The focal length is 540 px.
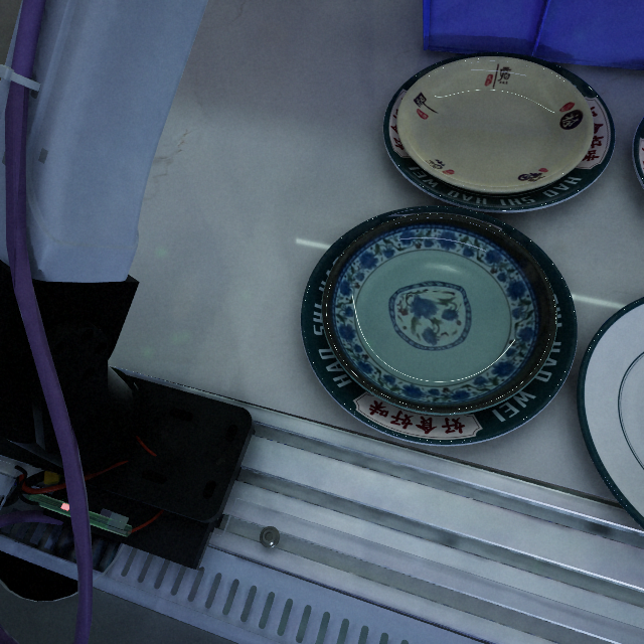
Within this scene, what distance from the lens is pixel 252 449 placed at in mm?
347

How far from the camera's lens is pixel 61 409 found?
0.188 meters

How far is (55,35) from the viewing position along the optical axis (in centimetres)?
19.3

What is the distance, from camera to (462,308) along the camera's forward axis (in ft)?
1.206

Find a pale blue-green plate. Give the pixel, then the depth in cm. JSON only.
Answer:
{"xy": [391, 292], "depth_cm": 37.9}

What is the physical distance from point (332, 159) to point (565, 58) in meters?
0.234

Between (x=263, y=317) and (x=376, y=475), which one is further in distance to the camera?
(x=263, y=317)

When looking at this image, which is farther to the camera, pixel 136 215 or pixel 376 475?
pixel 376 475

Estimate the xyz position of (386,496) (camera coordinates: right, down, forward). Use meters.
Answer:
(0.039, 0.106, 0.326)

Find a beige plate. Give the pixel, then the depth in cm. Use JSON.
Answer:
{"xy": [525, 125], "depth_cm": 44.3}

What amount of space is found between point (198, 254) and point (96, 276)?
196 millimetres

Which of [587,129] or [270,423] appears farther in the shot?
[587,129]

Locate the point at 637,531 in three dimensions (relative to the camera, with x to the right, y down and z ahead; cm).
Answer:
(18.0, 11.9, 30.6)

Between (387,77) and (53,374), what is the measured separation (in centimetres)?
43.1

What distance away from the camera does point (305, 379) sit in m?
0.367

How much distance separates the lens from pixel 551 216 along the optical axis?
1.356 ft

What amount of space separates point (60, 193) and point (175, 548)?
208 mm

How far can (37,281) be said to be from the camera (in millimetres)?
213

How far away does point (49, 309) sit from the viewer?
0.735 feet
